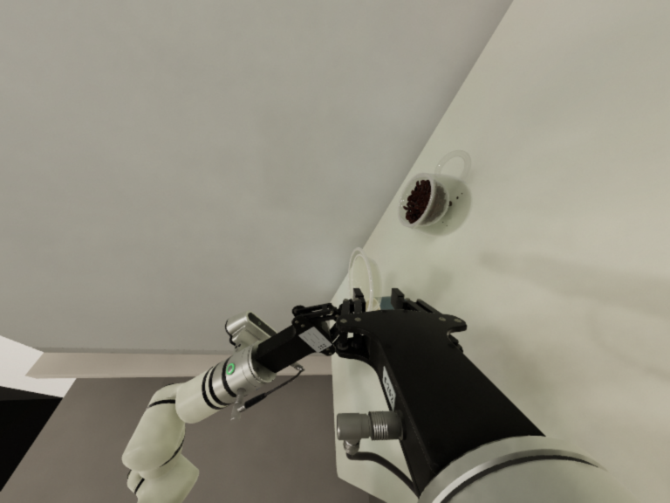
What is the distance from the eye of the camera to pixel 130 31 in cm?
31.9

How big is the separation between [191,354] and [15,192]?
1476 millimetres

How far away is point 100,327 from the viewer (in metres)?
1.115

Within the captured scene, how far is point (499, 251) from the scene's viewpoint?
272mm

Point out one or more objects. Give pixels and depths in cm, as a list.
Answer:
- glass [443, 202]: 29.9 cm

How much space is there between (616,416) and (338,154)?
0.538 m

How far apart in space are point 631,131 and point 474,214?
15.2 cm

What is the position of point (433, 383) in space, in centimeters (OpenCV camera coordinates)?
(4.2, 5.7, 8.6)

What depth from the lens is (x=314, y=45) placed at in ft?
1.129

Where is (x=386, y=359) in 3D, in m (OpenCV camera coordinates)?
(0.026, 0.056, 0.103)

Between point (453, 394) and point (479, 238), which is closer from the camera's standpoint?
point (453, 394)

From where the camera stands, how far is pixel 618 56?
7.63 inches

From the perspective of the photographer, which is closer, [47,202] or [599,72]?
[599,72]

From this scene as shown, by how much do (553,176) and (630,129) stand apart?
5.6 centimetres

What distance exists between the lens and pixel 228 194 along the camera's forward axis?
1.794 ft

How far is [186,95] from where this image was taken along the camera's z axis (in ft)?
1.258

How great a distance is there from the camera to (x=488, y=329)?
26.9 cm

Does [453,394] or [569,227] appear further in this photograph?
[569,227]
